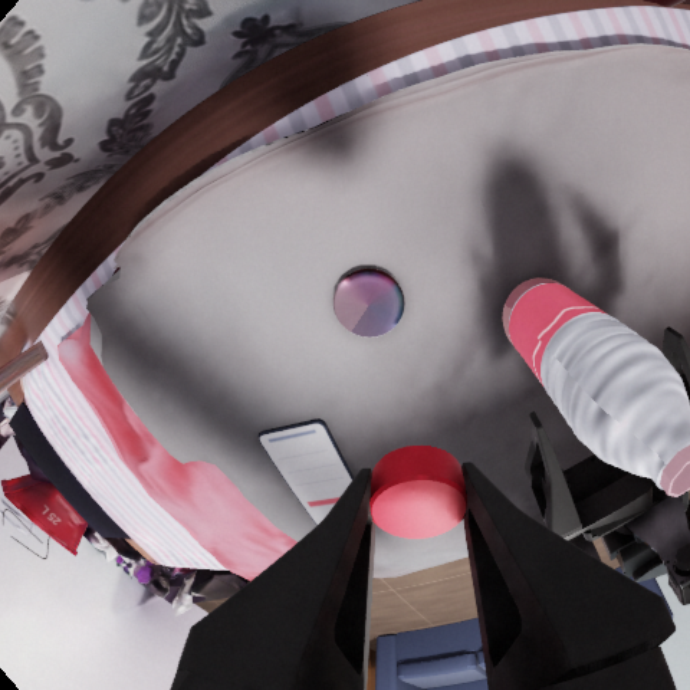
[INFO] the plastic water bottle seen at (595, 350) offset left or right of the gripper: 9.2 cm to the right
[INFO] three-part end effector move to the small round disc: 2.6 cm to the left, then 0.9 cm up, then 17.1 cm forward
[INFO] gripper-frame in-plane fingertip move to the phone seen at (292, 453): 10.9 cm to the left, then 15.0 cm down
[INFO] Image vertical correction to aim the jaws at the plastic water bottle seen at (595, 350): Up
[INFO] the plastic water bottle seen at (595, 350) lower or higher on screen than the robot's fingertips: Higher
